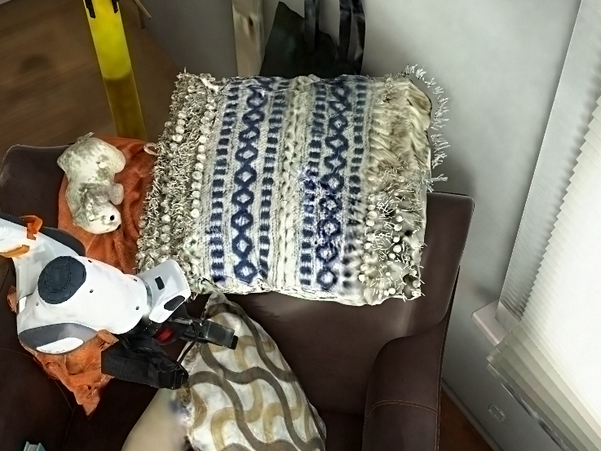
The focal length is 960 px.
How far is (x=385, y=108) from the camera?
1694 mm

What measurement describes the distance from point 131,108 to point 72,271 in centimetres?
88.7

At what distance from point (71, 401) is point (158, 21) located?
1507 mm

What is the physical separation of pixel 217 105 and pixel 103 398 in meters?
0.641

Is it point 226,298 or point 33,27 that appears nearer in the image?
point 226,298

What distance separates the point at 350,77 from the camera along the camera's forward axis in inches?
68.54

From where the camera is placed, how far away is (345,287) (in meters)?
1.537

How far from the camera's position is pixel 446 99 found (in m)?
1.770

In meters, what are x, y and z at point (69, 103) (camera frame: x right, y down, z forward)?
(-0.711, -0.374, 3.026)

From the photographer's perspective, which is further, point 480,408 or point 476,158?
point 480,408

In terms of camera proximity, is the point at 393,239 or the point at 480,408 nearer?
the point at 393,239

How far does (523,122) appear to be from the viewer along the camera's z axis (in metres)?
1.616

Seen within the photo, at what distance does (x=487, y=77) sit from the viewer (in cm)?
164.9

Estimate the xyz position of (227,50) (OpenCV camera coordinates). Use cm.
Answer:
(-19.7, -47.8, 266.1)

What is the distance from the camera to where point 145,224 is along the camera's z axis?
1.603 meters

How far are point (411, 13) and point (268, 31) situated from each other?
66.5cm

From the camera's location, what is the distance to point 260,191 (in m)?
1.590

